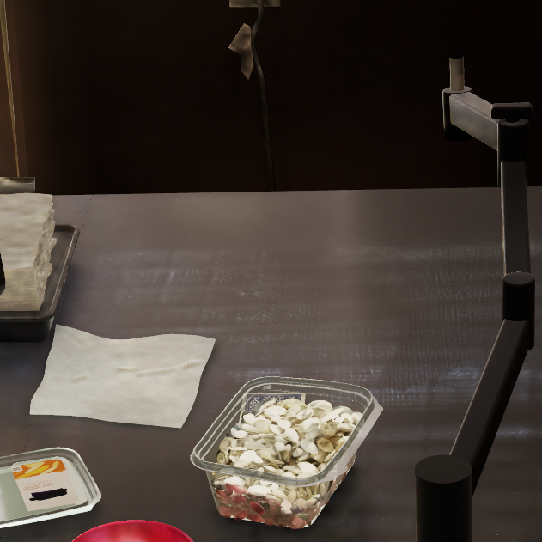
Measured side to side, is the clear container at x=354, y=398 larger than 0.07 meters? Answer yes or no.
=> yes
